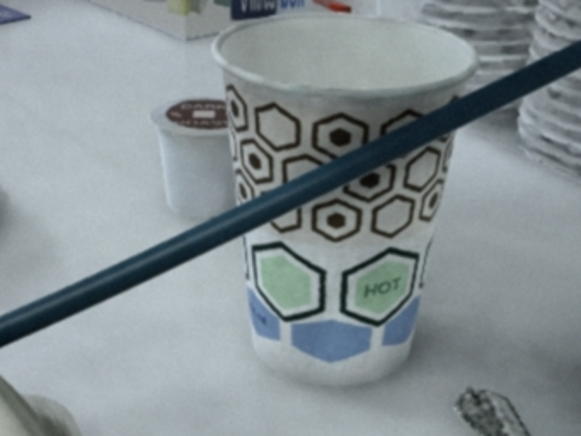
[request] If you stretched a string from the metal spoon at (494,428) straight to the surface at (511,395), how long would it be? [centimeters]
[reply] About 2.6 centimetres
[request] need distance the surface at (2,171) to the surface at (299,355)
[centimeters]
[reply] About 23.1 centimetres
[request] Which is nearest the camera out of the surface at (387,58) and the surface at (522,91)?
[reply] The surface at (522,91)
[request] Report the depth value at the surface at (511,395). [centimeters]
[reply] About 34.8 centimetres
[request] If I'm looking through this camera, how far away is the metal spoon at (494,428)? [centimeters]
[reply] About 32.5 centimetres
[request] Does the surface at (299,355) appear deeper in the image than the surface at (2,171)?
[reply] No
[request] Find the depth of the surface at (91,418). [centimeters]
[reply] About 33.3 centimetres
